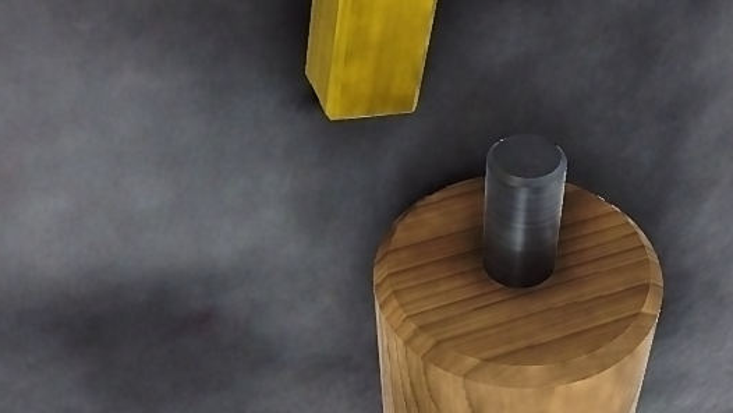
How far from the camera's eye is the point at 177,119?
0.123 metres

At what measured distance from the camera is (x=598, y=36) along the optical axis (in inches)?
5.39

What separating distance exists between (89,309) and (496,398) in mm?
59

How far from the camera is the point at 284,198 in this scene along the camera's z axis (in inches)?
5.44

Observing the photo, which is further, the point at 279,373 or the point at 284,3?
the point at 279,373

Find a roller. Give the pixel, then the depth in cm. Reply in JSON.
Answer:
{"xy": [491, 356], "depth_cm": 12.0}

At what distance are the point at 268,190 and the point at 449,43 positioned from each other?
32 mm

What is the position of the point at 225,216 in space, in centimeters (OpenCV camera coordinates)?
(-1.9, 0.2, 13.7)

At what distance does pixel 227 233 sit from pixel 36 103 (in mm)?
33

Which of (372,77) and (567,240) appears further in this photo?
(567,240)

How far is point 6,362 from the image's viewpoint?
0.142 m

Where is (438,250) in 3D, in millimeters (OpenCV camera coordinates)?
(10, 6, 134)

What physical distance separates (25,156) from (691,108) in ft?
0.326

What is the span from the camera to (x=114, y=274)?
0.137 meters

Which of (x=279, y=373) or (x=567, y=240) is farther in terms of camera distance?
(x=279, y=373)

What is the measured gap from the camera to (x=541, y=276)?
5.03 inches

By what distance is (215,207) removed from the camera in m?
0.135

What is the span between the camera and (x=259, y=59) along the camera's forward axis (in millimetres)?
121
